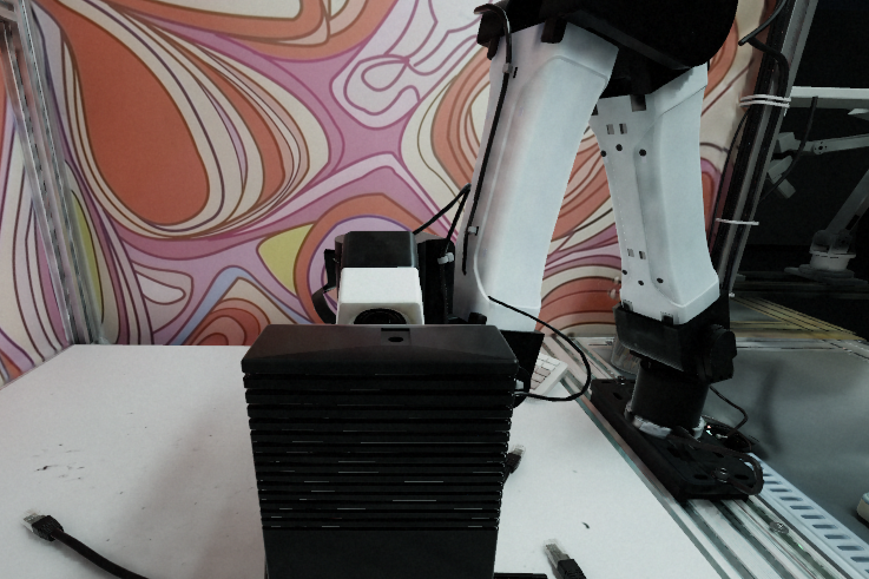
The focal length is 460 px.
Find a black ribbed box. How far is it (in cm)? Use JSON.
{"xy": [363, 408], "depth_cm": 11.4}
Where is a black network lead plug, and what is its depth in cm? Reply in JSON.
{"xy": [554, 550], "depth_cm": 33.5}
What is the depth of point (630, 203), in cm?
35.7
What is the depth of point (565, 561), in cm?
32.2
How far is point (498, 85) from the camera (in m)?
0.292
